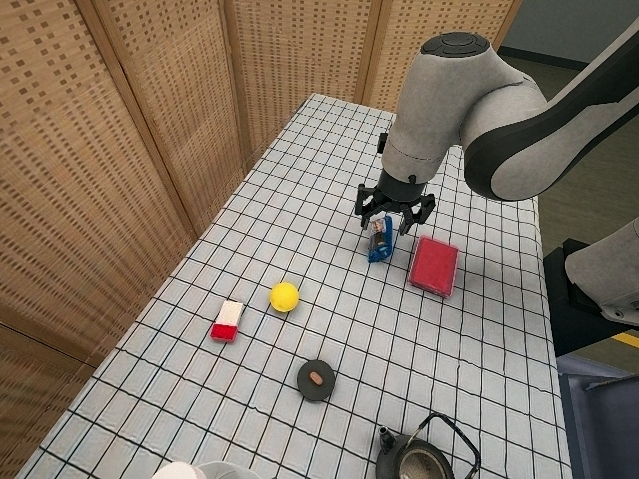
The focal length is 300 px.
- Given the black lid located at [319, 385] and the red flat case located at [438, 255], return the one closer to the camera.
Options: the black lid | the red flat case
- the black lid
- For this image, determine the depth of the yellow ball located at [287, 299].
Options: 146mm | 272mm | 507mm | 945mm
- 507mm
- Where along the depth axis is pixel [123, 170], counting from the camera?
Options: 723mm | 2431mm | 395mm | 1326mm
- 723mm
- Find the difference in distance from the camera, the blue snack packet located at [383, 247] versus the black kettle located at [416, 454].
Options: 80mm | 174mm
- 174mm
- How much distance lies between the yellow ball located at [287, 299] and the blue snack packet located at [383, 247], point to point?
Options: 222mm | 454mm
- 222mm
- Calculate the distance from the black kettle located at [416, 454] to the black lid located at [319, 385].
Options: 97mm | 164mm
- 164mm
